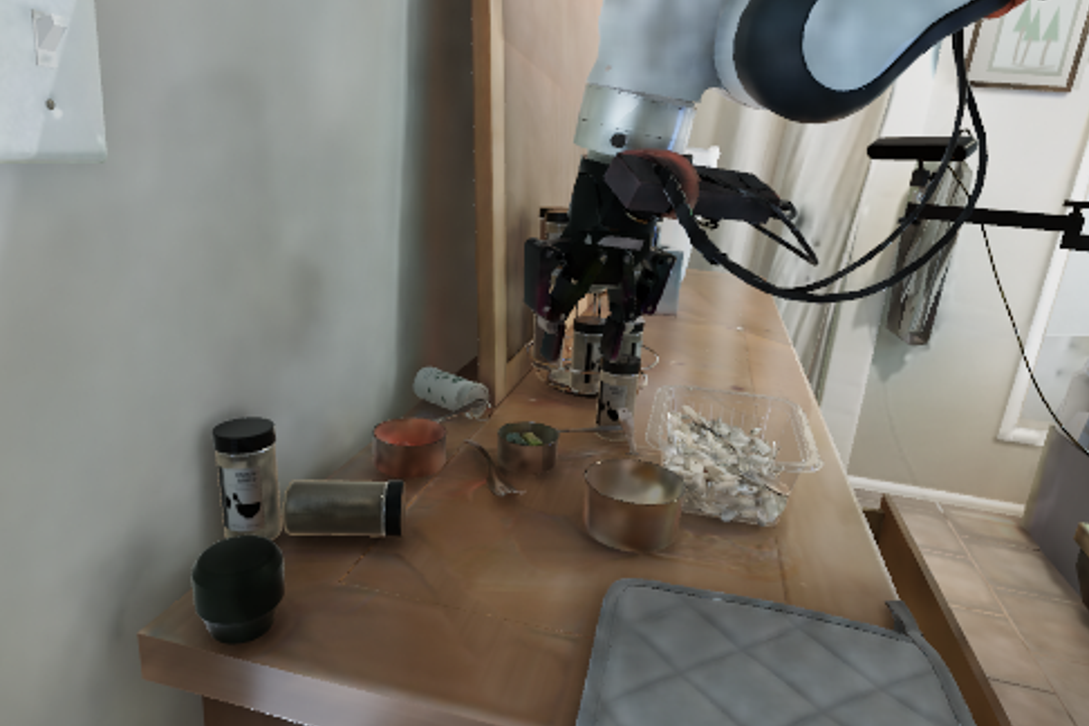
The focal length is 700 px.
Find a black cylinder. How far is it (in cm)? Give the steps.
Location: (227, 574)
Edge pixels: (237, 535), (237, 642)
Size in pixels = 642 - 535 = 107 px
Actual size ≈ 6.4 cm
Distance from the camera = focal length · actual size / size in pixels = 700 · 6.4 / 107 = 41.9 cm
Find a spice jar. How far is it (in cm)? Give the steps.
Location: (341, 514)
Edge pixels: (282, 507), (385, 507)
Size in pixels = 385 - 282 = 103 px
Actual size ≈ 7.7 cm
Distance from the camera = focal length · actual size / size in pixels = 700 · 7.7 / 103 = 52.3 cm
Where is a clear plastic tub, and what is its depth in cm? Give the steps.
Location: (689, 464)
Edge pixels: (645, 440), (819, 469)
Size in pixels = √((819 - 645)² + (469 - 440)²) = 176 px
Actual size ≈ 14.1 cm
Distance from the camera = focal length · actual size / size in pixels = 700 · 14.1 / 176 = 56.1 cm
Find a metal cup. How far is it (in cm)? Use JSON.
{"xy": [415, 455], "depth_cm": 64.9}
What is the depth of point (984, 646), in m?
1.859
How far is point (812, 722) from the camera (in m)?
0.383
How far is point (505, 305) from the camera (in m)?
0.857
